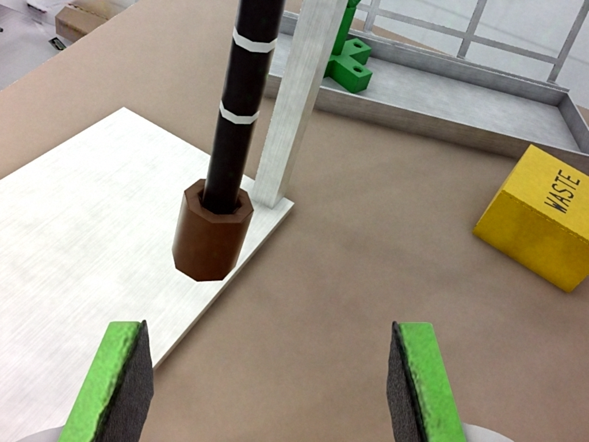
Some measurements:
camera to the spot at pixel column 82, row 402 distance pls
99 millimeters
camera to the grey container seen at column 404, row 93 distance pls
599 millimeters
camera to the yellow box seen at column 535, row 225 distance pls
430 millimeters
